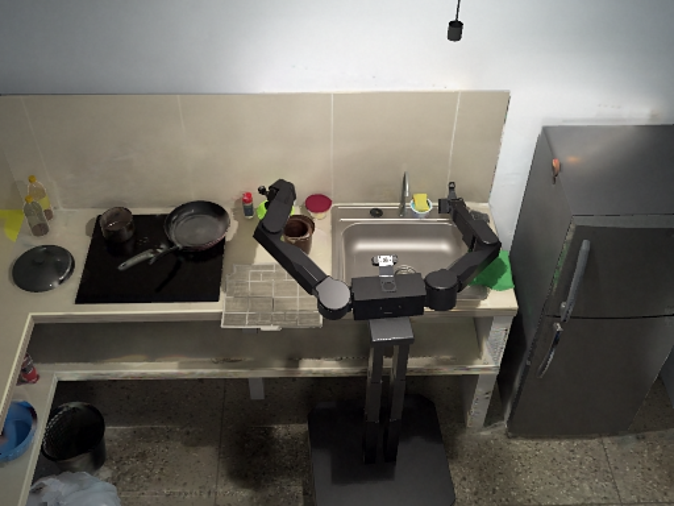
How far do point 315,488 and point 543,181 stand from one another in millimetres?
1628

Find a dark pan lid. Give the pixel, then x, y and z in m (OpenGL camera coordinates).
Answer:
(40, 270), at (-1.236, -0.074, -3.244)

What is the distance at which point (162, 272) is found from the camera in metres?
3.290

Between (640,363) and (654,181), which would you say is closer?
(654,181)

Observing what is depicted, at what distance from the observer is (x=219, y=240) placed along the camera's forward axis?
11.064 ft

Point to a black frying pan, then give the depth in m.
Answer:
(200, 220), 3.498 m

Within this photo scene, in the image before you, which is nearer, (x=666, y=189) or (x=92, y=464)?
(x=666, y=189)

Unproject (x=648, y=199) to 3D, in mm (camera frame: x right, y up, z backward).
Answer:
(1152, 197, -2883)

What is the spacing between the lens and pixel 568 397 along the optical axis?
357.1 centimetres

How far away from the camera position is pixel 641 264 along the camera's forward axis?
2920mm

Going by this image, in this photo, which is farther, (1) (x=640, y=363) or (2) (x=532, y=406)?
(2) (x=532, y=406)

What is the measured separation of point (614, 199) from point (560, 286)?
0.392m

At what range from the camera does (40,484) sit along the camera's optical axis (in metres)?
3.418

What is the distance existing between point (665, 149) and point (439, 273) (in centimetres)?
106.1

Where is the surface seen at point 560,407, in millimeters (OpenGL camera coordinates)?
(1041, -722, -3636)

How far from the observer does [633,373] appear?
3459mm

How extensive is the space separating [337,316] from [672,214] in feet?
4.177

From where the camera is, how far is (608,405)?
3.635 meters

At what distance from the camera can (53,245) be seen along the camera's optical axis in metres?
3.359
